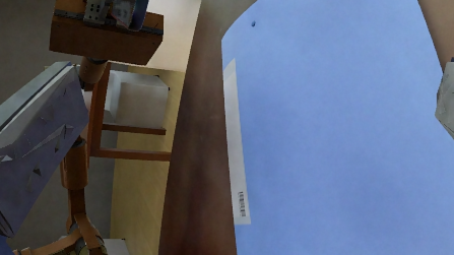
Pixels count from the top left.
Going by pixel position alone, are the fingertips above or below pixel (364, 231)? Above.
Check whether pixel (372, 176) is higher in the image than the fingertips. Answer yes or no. No.
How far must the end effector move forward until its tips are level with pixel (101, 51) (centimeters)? 36.0
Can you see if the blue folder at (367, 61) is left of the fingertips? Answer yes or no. No.
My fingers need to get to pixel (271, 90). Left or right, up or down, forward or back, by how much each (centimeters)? right 1.1; down 10.2; forward 19.9
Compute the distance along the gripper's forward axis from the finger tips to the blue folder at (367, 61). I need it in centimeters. 14.5
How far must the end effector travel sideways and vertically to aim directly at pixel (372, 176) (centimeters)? right 7.4; down 11.6
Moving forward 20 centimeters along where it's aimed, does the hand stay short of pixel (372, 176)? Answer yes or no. No.
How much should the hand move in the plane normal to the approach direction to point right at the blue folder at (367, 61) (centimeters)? right 7.6; down 5.3
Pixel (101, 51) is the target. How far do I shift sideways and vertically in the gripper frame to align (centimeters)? left 22.6; down 11.5
